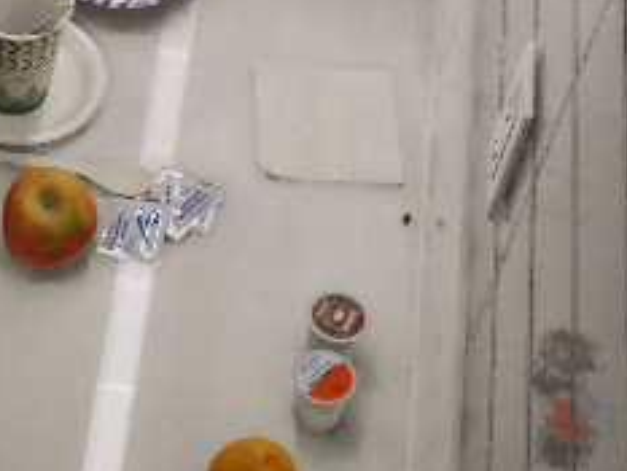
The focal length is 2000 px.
(1) I want to know how far the white napkin at (361, 125) is from the camera. In feet, please.
Solution: 5.6 feet.
(2) Between the spot at pixel (488, 466) and the cream plastic spoon at (133, 181), which is nearer the lens?
Solution: The spot at pixel (488, 466).
(3) Is the spot at pixel (504, 259) set back farther from the camera than the spot at pixel (122, 9)?
Solution: No.
(4) What's the as-the-crow-flies distance from the red apple at (60, 222) to the white napkin at (361, 125) (feet)?
Solution: 1.0 feet.
(5) What's the straight distance from the cream plastic spoon at (133, 181) over to the spot at pixel (289, 103) (feet)?
Solution: 0.5 feet.
